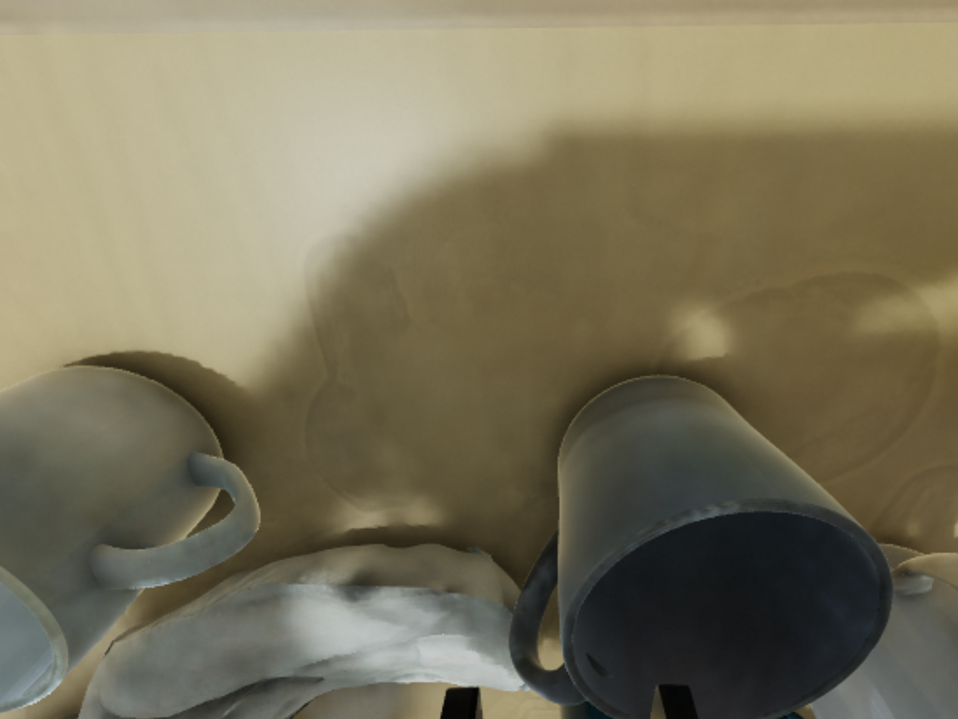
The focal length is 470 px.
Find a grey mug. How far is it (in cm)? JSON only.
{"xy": [654, 532], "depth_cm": 10.6}
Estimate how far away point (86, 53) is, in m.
0.131
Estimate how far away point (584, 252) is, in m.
0.162
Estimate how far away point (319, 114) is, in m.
0.140
